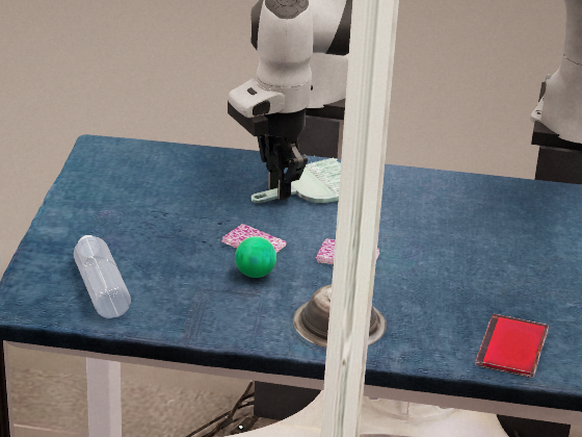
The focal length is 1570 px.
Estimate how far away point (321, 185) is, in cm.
265.3
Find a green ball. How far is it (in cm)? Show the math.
Pixel: (258, 259)
Endpoints: (234, 256), (276, 256)
Apparent span = 276 − 234 = 42 px
Real span ≈ 6.4 cm
Depth = focal length × real span / apparent span = 1570 × 6.4 / 42 = 239.2 cm
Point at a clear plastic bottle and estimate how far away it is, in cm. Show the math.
Pixel: (96, 278)
Endpoints: (85, 284), (118, 269)
Apparent span = √((118 − 85)² + (284 − 269)²) = 36 px
Real span ≈ 5.5 cm
Depth = focal length × real span / apparent span = 1570 × 5.5 / 36 = 239.9 cm
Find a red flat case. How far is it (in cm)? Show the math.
Pixel: (506, 337)
Endpoints: (483, 339), (541, 351)
Apparent span = √((541 − 483)² + (351 − 339)²) = 59 px
Real span ≈ 8.4 cm
Depth = focal length × real span / apparent span = 1570 × 8.4 / 59 = 223.5 cm
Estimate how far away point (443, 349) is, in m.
2.288
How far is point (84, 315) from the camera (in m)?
2.353
